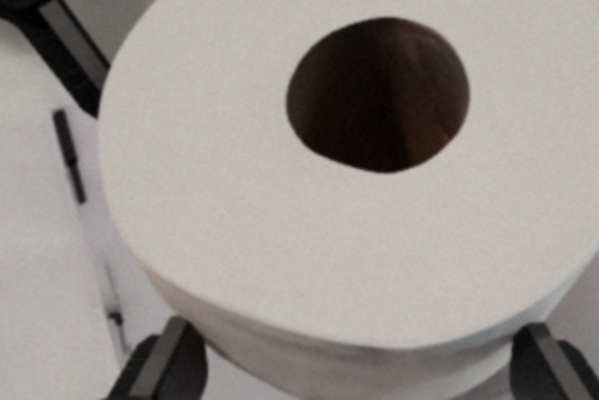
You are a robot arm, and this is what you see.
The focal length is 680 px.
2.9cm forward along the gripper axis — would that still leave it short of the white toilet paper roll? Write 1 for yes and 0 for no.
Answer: 1
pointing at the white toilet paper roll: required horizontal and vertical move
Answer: right: 0.8cm / up: 4.4cm
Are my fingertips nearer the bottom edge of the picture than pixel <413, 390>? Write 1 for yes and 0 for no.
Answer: 0
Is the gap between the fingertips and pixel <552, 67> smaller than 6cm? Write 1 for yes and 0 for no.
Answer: 0
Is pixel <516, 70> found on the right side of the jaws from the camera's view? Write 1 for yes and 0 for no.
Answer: 1
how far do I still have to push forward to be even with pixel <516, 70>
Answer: 0.8cm
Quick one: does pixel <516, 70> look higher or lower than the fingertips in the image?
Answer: higher
